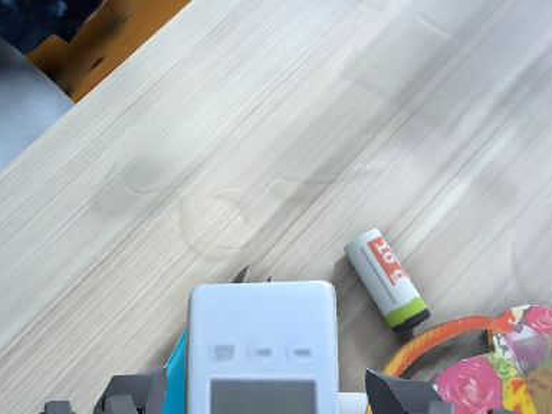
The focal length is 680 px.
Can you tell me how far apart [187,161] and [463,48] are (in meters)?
0.134

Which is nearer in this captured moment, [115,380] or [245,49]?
[115,380]

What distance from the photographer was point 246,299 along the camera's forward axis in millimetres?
246

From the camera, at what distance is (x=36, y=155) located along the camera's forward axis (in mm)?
281

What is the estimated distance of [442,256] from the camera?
27.9cm

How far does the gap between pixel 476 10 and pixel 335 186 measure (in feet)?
0.357

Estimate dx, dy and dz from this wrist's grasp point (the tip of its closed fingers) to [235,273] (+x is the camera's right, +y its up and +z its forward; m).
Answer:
(-0.013, 0.029, 0.040)

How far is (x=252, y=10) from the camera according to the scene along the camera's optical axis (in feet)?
1.009

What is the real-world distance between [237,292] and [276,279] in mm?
29

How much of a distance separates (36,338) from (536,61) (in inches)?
9.64

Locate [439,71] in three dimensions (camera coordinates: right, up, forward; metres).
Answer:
(0.072, 0.060, 0.304)

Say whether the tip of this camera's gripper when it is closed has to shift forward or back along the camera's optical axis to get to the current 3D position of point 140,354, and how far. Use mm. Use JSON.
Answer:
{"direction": "forward", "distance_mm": 29}

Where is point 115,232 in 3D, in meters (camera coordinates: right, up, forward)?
(-0.066, -0.010, 0.273)

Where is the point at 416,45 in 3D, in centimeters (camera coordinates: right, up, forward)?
(6.3, 7.3, 30.7)

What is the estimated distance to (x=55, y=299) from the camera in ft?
0.865

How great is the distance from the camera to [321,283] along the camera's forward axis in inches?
9.85

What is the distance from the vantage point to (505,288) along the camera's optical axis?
0.277 metres

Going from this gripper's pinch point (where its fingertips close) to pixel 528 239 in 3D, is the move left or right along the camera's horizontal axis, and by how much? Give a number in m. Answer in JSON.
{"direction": "right", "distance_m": 0.107}

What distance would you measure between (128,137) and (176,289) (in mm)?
69

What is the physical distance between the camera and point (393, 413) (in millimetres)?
184

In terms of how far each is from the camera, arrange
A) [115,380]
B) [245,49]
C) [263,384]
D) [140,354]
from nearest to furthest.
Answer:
[115,380] → [263,384] → [140,354] → [245,49]

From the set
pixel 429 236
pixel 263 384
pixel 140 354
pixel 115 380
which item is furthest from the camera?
pixel 429 236

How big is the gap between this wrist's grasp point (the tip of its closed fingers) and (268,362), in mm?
8

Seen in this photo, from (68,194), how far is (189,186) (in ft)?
0.165

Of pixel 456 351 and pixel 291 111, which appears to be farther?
pixel 291 111

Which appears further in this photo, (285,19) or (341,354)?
(285,19)

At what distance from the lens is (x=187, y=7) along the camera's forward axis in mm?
306
